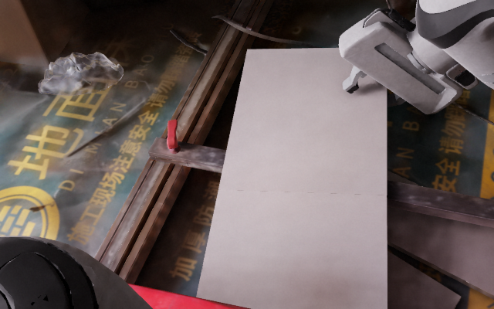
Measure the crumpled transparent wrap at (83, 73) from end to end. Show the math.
True span ≈ 14.5 cm
Edges: (44, 75), (123, 72)
Span in pixels = √((123 − 44)² + (75 − 72)²) = 79 px
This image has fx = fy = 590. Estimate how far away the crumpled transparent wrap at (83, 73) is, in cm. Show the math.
Distance = focal length × true span ÷ span in pixels = 590 × 14.5 ÷ 79 = 108.3 cm
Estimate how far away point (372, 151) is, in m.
0.801
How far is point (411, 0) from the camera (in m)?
1.094
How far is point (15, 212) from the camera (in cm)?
89.1
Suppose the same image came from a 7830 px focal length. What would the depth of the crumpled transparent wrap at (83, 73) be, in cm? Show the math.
Distance = focal length × true span ÷ span in pixels = 7830 × 14.5 ÷ 79 = 1437.2 cm
